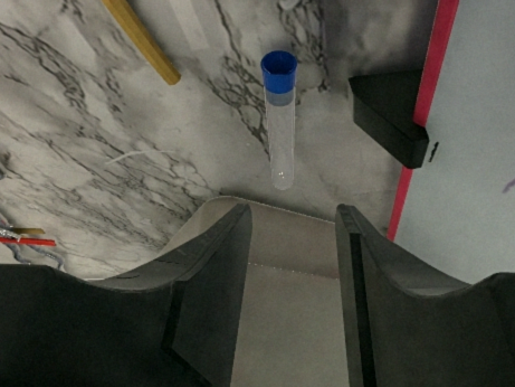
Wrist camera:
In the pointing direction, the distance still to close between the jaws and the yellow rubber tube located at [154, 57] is 1.2 in.
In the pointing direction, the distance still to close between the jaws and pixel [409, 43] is 1.6 in.
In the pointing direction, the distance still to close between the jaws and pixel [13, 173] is 1.7 in.
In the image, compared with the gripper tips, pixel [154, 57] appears higher.
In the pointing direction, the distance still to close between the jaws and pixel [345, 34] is 1.6 in.
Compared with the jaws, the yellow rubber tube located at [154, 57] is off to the left.
